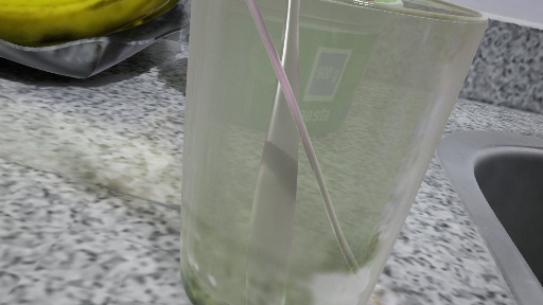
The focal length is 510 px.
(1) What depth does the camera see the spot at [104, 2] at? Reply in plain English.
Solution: Relative to the camera, the spot at [104, 2] sits at a depth of 36.1 cm.
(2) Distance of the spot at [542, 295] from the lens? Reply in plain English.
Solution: Relative to the camera, the spot at [542, 295] sits at a depth of 21.2 cm.
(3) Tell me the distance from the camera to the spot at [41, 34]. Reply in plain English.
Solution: The distance between the lens and the spot at [41, 34] is 36.3 cm.
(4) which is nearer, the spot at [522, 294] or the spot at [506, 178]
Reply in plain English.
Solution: Comparing the spot at [522, 294] with the spot at [506, 178], the nearer to the camera is the spot at [522, 294].
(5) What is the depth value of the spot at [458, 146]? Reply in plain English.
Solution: The camera is separated from the spot at [458, 146] by 37.3 cm.
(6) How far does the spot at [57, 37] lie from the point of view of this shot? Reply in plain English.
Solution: The spot at [57, 37] sits 36.7 cm from the camera.
